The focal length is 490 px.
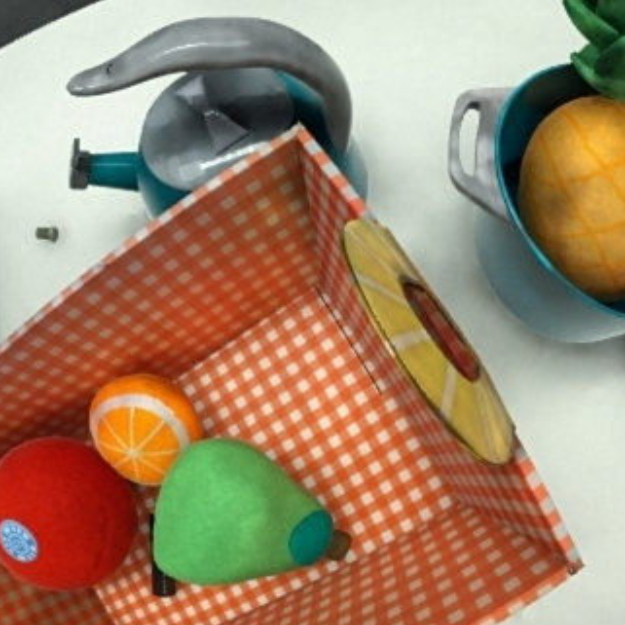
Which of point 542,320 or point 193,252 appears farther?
point 542,320

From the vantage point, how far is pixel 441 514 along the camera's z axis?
0.687 ft

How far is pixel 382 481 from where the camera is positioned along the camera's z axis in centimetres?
21.8

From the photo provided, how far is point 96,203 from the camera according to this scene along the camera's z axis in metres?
0.292

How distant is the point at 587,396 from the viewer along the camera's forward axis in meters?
0.224

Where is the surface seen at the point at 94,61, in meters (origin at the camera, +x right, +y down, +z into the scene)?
(-0.163, -0.201, 0.321)

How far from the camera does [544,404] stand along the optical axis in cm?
22.7

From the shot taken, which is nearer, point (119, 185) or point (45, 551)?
point (45, 551)

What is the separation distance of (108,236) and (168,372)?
0.106 meters

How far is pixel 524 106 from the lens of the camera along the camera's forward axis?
7.59 inches

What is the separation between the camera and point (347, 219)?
0.543 feet

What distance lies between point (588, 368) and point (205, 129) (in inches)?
8.59

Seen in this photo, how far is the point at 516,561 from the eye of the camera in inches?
5.61

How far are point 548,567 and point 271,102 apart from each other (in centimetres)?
20.5

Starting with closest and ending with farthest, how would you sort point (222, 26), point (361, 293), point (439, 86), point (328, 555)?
point (361, 293), point (222, 26), point (328, 555), point (439, 86)

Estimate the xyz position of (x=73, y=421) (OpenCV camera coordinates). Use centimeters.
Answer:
(-12.6, 5.5, 23.0)

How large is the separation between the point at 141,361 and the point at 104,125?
0.616ft
